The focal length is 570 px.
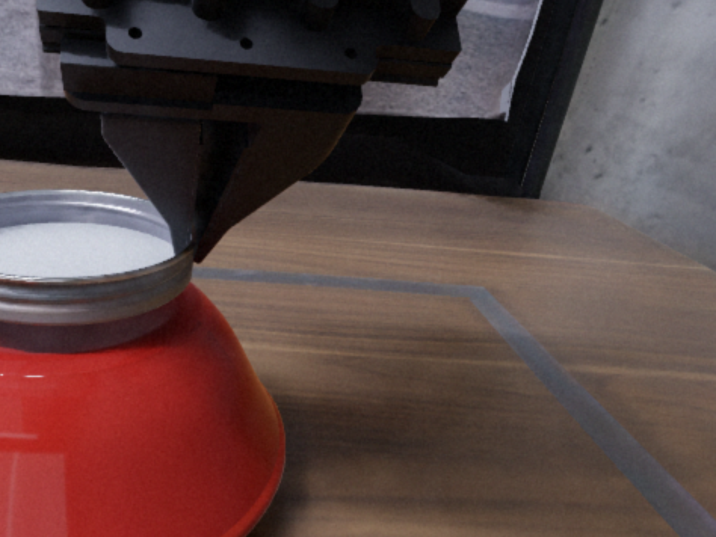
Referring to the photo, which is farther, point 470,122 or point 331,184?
point 470,122

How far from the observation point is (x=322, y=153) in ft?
0.45

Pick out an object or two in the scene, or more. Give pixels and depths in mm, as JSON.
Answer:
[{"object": "red bowl", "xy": [18, 512], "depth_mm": 122}, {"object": "silver jar lid", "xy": [44, 273], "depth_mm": 159}]

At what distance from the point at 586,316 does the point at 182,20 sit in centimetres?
36.7

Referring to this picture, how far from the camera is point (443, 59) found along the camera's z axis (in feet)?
0.41

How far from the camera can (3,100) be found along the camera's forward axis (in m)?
0.54

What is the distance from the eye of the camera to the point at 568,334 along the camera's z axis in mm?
388

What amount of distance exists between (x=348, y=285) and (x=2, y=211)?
24.0 cm

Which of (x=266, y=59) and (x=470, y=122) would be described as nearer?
(x=266, y=59)

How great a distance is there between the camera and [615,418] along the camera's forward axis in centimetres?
30.8

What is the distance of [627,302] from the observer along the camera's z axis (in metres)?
0.46

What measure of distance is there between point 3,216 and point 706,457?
12.32 inches

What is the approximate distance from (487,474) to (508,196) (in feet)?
1.56

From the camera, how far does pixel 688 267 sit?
552 mm

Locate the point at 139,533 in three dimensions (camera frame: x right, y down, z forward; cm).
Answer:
(-5.8, 7.0, 13.6)

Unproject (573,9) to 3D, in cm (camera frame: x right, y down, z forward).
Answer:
(18.5, -24.1, 64.7)

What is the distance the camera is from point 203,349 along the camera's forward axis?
6.67 inches
